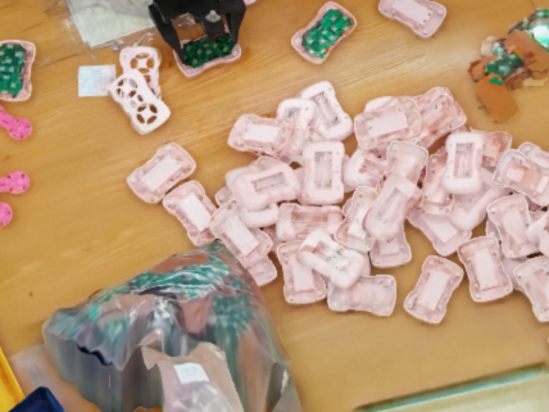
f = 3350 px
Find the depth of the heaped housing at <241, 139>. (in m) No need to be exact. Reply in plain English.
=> Somewhere near 4.5 m.
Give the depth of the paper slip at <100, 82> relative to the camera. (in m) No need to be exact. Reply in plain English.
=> It's about 4.5 m away.
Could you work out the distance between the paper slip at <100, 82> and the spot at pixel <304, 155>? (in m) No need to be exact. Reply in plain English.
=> The distance is about 0.3 m.
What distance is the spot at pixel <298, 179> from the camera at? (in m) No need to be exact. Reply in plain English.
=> Close to 4.5 m.
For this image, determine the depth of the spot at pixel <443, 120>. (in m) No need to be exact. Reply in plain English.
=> That's 4.5 m.
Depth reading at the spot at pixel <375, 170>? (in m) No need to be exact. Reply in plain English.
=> Its depth is about 4.5 m.
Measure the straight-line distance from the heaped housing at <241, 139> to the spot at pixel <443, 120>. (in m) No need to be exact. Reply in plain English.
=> Roughly 0.3 m.
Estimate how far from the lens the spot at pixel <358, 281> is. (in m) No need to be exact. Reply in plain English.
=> It's roughly 4.4 m from the lens.
